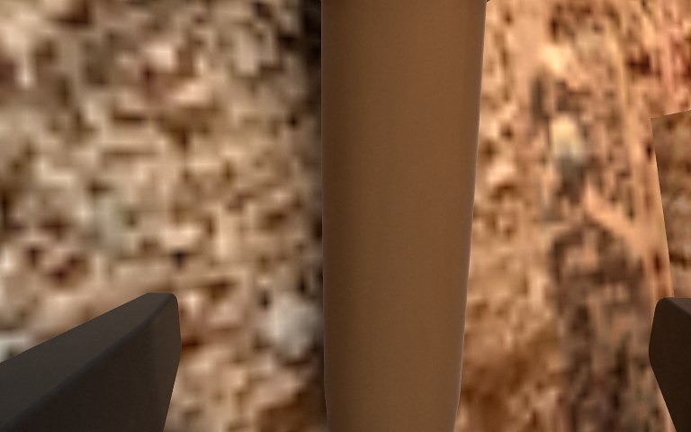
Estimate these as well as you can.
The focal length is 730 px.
the surface at (450, 240) z distance from camera (centimetres): 15
Distance (the surface at (360, 377), the surface at (450, 240)) (centimetres): 3
dist the surface at (109, 328) to the surface at (412, 42) (centimetres): 8
the surface at (360, 377)-the surface at (109, 328) closer to camera: surface at (109, 328)
camera-to-surface at (412, 42) distance (centimetres): 14
the surface at (329, 338) depth estimate (centimetres): 16
spatial distance the surface at (357, 107) to the surface at (458, 332) (centimetres): 5
the surface at (458, 332) distance from viewpoint (centimetres): 15
